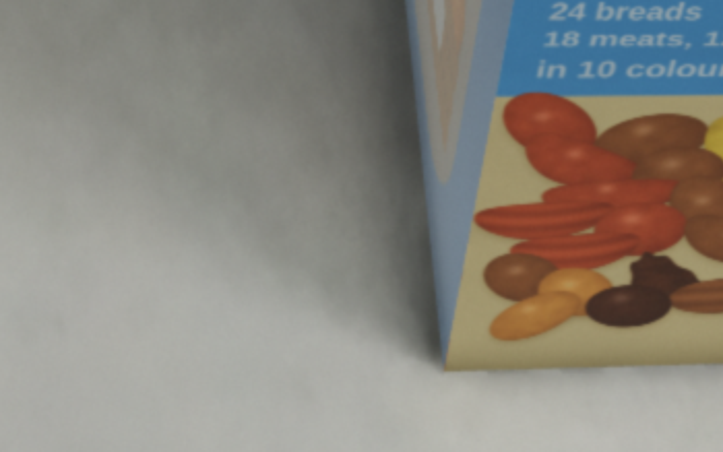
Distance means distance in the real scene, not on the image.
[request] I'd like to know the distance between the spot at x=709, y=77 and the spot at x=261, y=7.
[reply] approx. 12.9 cm
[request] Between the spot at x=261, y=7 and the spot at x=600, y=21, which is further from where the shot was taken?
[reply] the spot at x=261, y=7
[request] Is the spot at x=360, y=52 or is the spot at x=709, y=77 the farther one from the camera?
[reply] the spot at x=360, y=52
